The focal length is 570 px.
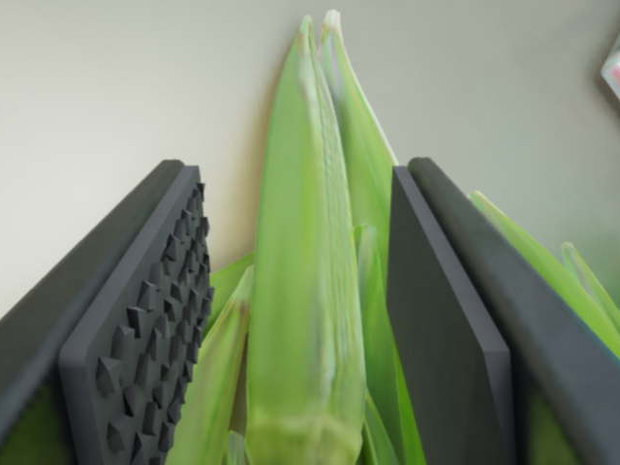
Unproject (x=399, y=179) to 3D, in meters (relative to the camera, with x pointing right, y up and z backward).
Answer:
(0.013, 0.007, -0.080)

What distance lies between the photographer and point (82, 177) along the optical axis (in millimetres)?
132

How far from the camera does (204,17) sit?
167 mm

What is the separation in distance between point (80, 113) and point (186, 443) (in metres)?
0.082

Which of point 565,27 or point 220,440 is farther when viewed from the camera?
point 565,27

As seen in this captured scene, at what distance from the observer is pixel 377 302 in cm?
13.4

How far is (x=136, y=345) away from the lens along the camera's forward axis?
0.179ft

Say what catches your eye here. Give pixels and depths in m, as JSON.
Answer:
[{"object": "okra pod", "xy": [298, 250], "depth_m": 0.115}]

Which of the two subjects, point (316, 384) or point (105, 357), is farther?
point (316, 384)

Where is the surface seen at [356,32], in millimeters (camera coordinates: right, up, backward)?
(16, 71, -203)

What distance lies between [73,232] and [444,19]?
17.8cm

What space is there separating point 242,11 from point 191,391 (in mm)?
121

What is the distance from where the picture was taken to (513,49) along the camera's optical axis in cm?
26.1

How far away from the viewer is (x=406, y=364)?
0.076m

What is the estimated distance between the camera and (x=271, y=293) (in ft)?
0.360

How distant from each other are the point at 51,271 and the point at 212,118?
110mm

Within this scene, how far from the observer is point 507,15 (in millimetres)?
268

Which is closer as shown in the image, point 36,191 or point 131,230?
point 131,230
